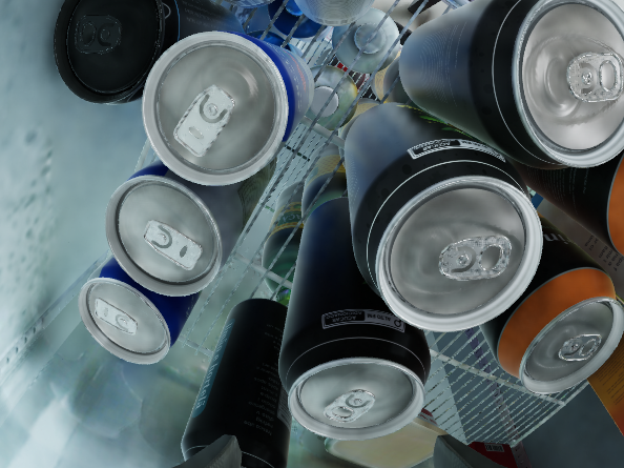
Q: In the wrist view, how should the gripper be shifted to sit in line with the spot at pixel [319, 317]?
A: 0.7 cm to the left, 4.8 cm up
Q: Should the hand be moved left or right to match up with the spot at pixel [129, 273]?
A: left
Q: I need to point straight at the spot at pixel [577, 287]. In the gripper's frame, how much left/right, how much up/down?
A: 9.4 cm to the right, 6.0 cm up
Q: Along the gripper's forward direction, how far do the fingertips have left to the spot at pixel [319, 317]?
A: 2.6 cm
